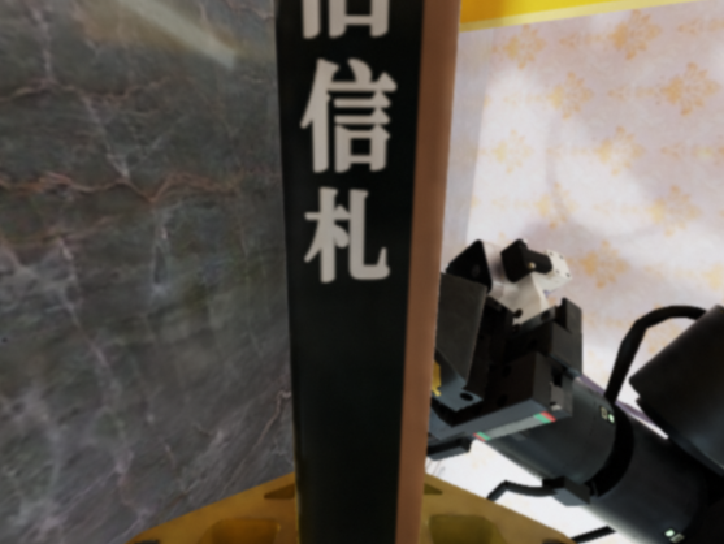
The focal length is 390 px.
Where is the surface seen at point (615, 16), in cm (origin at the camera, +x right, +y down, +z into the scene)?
(31.3, -31.8, 48.9)

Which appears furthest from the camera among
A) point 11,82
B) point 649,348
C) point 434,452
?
point 649,348

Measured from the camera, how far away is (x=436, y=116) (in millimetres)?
27

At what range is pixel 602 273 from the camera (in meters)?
0.509

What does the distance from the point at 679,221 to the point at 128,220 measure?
22.69 inches

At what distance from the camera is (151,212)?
0.098m

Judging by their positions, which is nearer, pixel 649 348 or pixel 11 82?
pixel 11 82

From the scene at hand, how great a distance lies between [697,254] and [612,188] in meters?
0.117

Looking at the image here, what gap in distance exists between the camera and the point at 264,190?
0.136 m

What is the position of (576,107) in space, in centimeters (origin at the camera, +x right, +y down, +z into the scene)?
(27.5, -21.3, 51.1)

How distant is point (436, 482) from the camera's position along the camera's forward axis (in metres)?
0.076

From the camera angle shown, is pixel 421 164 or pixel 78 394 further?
pixel 78 394

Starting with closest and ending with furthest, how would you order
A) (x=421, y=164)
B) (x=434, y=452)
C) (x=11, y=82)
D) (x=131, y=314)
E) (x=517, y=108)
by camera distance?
(x=421, y=164) < (x=11, y=82) < (x=131, y=314) < (x=434, y=452) < (x=517, y=108)

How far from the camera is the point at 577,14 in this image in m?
0.236

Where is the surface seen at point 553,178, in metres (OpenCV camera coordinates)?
(0.251, -0.124, 0.526)

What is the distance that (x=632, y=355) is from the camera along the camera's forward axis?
23.0cm

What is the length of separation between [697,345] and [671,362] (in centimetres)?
1.4

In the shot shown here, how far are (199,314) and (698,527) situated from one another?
0.251 meters

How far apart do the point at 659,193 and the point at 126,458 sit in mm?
581

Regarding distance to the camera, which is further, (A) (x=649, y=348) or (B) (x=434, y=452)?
(A) (x=649, y=348)

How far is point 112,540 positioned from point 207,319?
0.198 feet

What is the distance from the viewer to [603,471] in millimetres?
203

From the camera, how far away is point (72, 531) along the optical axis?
3.61 inches
